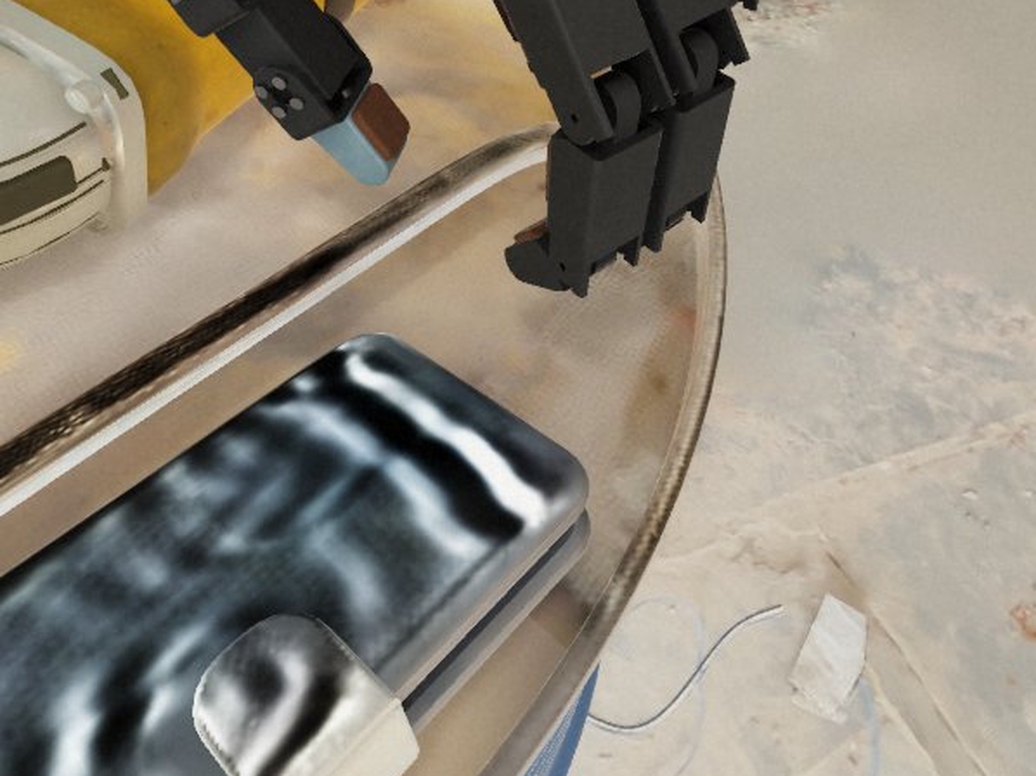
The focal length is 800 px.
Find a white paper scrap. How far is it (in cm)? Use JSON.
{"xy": [841, 626], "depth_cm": 110.6}
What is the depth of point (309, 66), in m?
0.218
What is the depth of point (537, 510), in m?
0.180
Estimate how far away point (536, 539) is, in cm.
17.5
